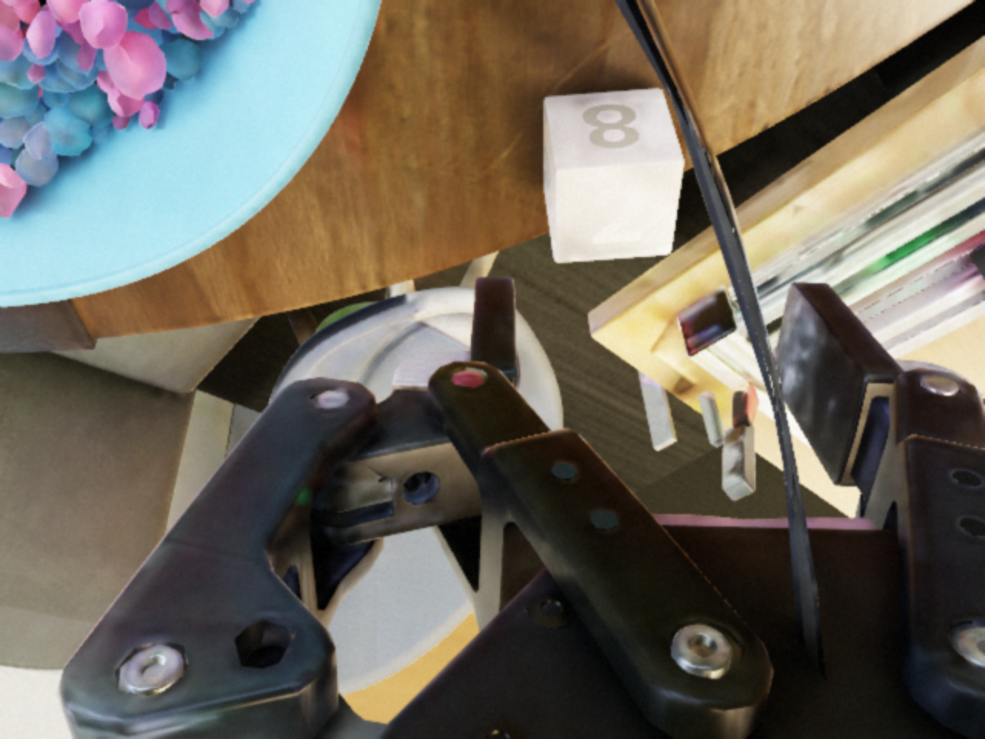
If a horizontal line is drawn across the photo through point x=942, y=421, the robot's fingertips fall above it.
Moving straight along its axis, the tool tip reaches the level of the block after 38 mm.
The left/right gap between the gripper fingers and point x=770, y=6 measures 35 mm to the right.
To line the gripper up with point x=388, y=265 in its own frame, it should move 60 mm to the left and 23 mm down.
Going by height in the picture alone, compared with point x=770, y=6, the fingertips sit lower.
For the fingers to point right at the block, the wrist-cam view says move up.
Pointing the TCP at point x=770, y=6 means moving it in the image up.
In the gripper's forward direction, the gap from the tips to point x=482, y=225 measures 79 mm.
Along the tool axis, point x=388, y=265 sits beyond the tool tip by 83 mm.
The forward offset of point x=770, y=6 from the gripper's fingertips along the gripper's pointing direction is 59 mm.
